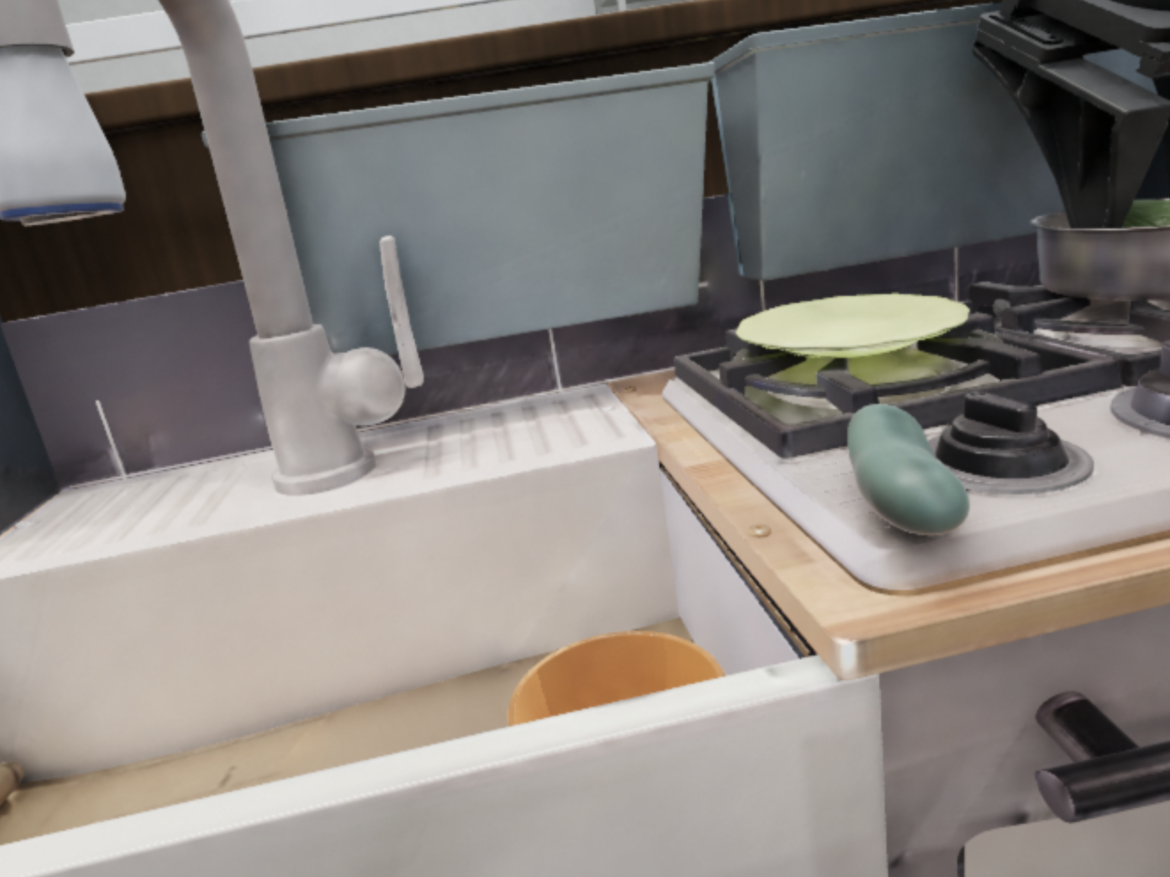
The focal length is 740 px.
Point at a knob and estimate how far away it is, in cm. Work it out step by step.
Position in the image: (1018, 442)
Edge pixels: (996, 478), (1015, 400)
Size in the image = √((1015 - 996)² + (478 - 400)²) = 80 px
Physical size ≈ 2.5 cm
Distance from the camera = focal length · physical size / size in the image = 740 · 2.5 / 80 = 23.1 cm
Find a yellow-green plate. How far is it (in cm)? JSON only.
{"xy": [874, 326], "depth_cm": 33.3}
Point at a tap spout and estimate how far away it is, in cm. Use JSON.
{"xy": [27, 87], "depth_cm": 20.9}
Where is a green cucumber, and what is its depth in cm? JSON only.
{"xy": [881, 456], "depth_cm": 20.4}
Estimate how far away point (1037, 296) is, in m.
0.369
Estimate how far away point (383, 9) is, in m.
0.379
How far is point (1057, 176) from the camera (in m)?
0.342
